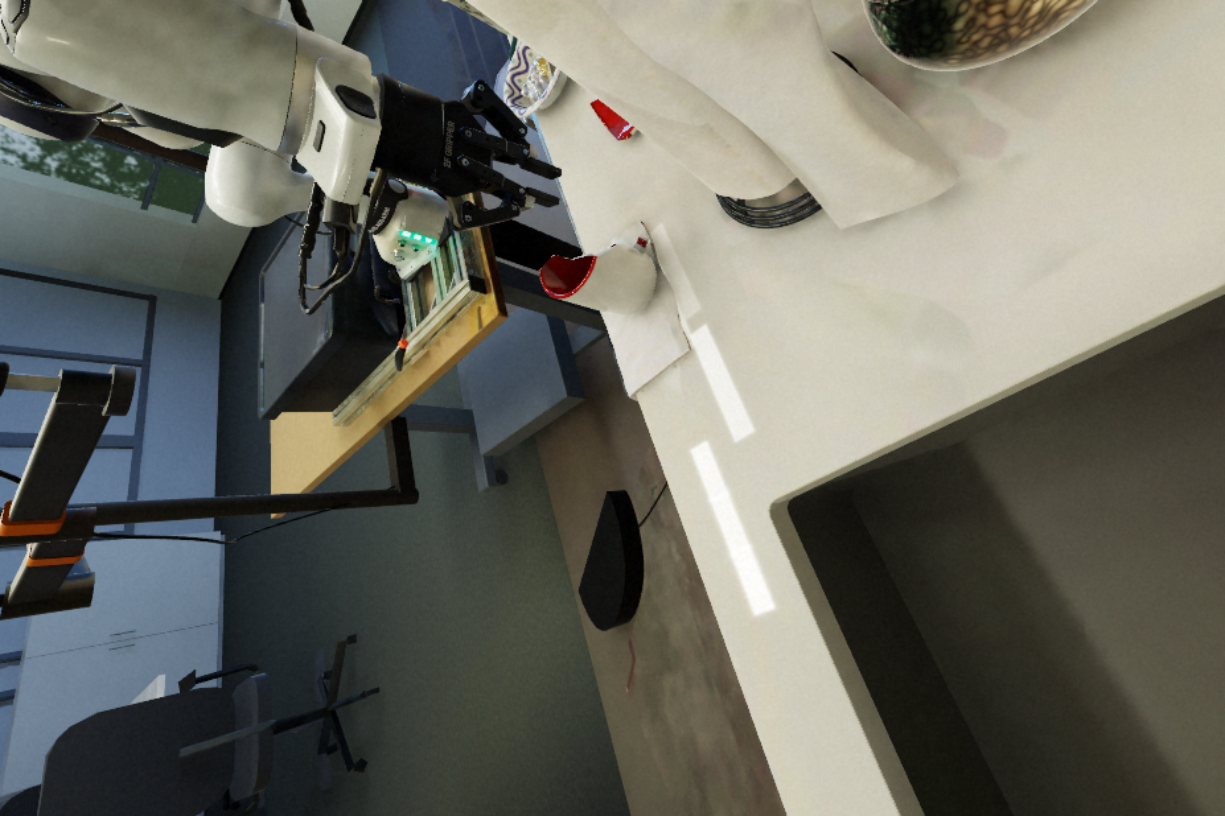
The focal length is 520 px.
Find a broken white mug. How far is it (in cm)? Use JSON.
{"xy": [595, 279], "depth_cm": 52.7}
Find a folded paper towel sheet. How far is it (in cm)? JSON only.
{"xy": [654, 343], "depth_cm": 59.3}
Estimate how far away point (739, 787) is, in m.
1.356
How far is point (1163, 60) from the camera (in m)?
0.347
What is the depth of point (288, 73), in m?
0.341
